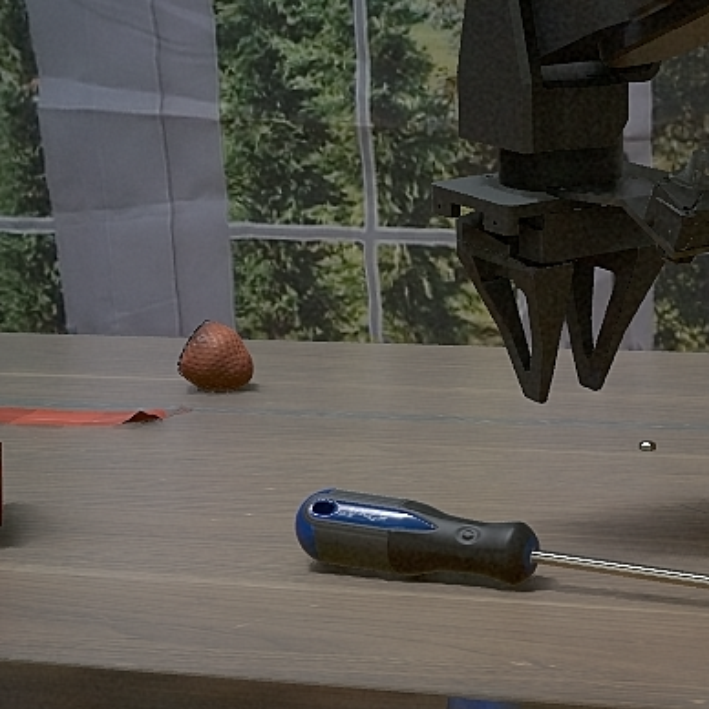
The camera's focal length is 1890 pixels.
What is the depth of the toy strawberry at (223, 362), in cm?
124.3
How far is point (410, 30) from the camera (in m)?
1.383
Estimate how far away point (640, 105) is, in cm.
135.2
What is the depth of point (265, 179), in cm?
144.5
